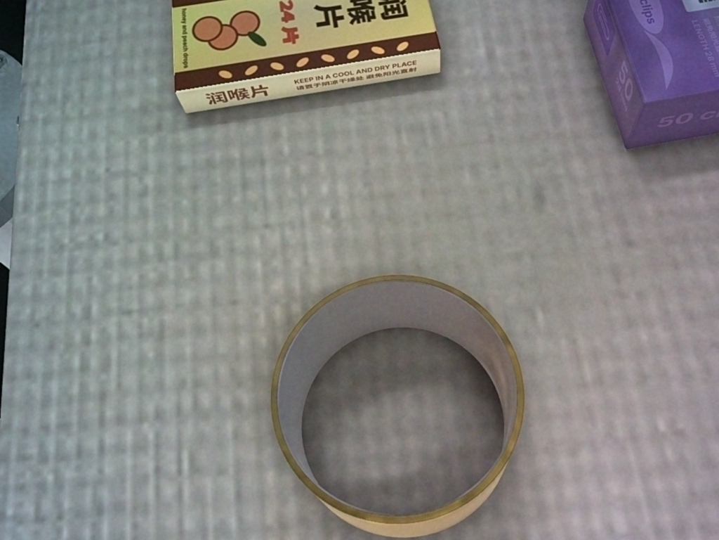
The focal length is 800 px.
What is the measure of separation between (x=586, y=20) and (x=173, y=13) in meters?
0.198

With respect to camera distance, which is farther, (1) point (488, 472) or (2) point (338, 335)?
(2) point (338, 335)

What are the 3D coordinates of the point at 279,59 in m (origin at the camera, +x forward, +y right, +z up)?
(0.370, -0.037, 0.097)

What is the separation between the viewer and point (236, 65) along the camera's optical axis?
0.370m

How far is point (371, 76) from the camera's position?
375 mm

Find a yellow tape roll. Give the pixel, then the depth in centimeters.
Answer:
(479,330), 29.2 centimeters

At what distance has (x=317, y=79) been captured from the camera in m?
0.372

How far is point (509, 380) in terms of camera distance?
0.280 m

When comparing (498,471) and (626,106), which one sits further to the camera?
(626,106)

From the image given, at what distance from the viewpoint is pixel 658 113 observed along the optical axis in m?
0.331

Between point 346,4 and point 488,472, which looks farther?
point 346,4

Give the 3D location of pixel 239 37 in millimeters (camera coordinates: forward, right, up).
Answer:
(377, -57, 110)

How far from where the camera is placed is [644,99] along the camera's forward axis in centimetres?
32.3

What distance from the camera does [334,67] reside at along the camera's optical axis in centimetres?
36.6

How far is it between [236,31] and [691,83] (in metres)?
0.204

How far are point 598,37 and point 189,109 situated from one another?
193 mm

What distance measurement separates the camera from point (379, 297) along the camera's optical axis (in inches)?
11.77

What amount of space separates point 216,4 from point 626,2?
19.0 centimetres
